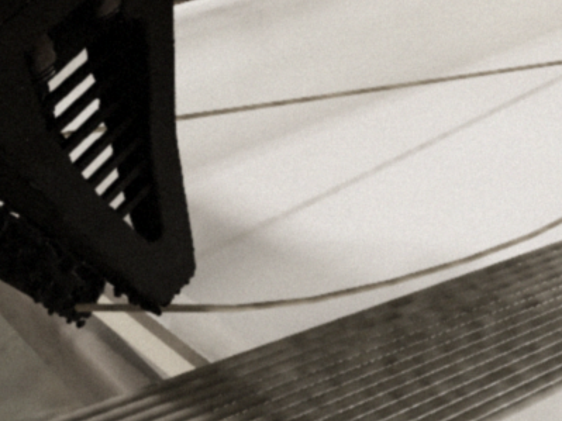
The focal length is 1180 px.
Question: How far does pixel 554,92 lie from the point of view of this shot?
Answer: Estimated at 0.532m.

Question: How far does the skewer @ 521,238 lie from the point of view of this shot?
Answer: Estimated at 0.389m.

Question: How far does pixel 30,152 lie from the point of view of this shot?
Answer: Estimated at 0.219m.

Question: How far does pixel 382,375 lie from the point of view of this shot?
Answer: Estimated at 0.267m.

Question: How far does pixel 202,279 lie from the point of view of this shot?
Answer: Estimated at 0.400m.

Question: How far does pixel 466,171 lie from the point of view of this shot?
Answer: Estimated at 0.468m.

